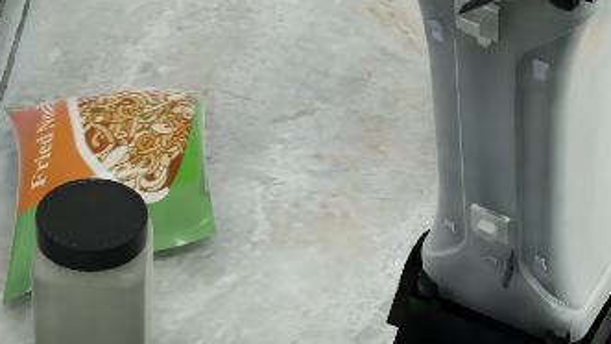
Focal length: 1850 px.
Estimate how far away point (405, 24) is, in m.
1.053
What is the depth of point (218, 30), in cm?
102.4
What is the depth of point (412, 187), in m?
0.943
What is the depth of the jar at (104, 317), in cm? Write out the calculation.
Real size: about 4.8 cm
Opposite edges: (33, 317), (151, 317)
Size in pixels = 151 - 33 = 118 px
Distance = focal length * real size / size in pixels = 1850 * 4.8 / 118 = 75.3 cm
